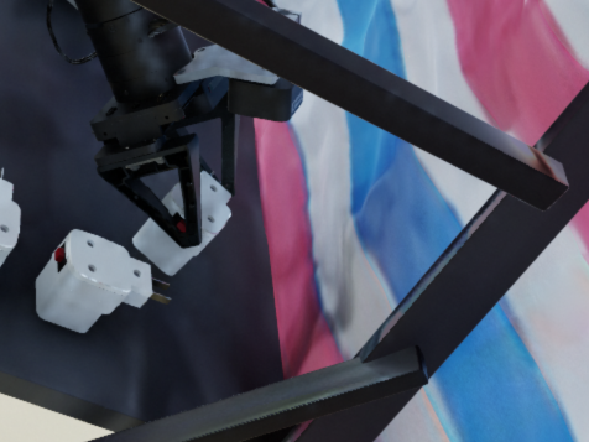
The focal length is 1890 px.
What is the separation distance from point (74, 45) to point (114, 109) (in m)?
0.205

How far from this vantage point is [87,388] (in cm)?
116.2

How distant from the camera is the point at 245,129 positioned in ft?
4.825

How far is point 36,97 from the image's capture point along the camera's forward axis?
4.381 ft

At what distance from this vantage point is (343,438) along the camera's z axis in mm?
1164

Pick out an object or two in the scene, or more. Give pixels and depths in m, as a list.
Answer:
- white electrical fitting (81, 284): 1.157 m

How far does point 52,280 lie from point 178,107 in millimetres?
135

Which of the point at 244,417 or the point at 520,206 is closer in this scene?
the point at 520,206

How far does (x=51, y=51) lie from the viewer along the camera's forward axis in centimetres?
138.5

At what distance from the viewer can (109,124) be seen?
3.961 ft

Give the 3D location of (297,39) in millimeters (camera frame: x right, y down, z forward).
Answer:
(2, -91, 942)

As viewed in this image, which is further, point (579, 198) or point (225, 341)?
point (225, 341)

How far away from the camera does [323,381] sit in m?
1.124

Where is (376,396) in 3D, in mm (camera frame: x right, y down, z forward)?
(49, 104, 1117)

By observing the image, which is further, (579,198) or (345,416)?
(345,416)

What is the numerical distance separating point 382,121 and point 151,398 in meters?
0.301

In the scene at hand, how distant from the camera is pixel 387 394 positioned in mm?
1116

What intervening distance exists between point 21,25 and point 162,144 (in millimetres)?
234
